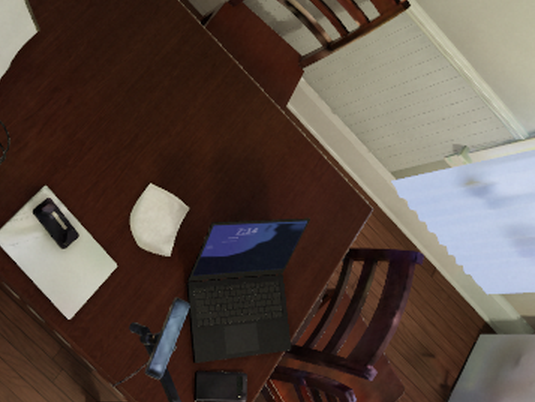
the white napkin seen at (158, 209) how wide
Answer in metres. Just the number. -> 0.15
the white rectangular mat seen at (69, 279) how wide
Answer in metres. Just the number. -> 0.19
If you measured the white rectangular mat seen at (69, 279) with a tape, what would you get along its longest side in metres? Just the number. -> 0.29
